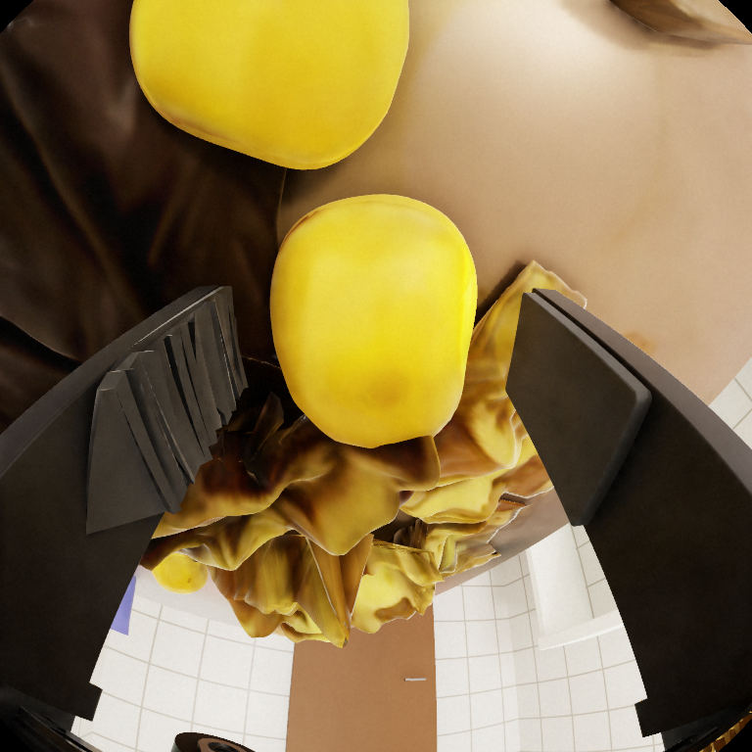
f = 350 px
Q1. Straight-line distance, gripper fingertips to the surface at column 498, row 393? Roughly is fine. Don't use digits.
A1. five centimetres

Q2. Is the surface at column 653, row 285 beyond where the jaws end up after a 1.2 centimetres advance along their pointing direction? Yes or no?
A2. yes

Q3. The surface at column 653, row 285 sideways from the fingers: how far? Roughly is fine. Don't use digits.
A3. right ten centimetres

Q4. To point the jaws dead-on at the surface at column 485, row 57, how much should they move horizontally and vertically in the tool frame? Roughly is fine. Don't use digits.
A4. right three centimetres / up seven centimetres

